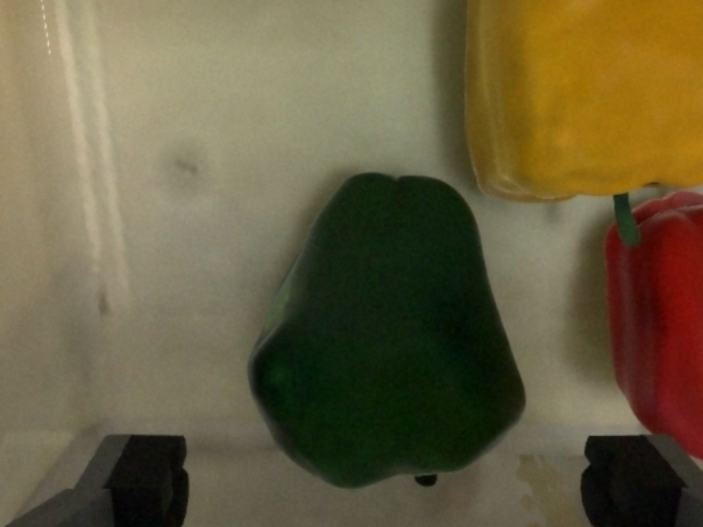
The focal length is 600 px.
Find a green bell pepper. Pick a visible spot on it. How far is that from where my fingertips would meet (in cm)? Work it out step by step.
Where the fingertips would meet: at (384, 459), depth ≈ 12.0 cm
Green bell pepper: at (353, 373), depth ≈ 15.7 cm
Ahead = object depth − fingertip depth = 15.7 − 12.0 = 3.7 cm
Right of the fingertips ≈ -0.5 cm
Down from the fingertips ≈ -0.7 cm
Straight-line distance = √(ahead² + right² + down²) = √(3.7² + (-0.5)² + (-0.7)²) = 3.8 cm
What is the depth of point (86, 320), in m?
0.219
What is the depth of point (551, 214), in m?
0.207
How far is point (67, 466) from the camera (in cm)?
21.0
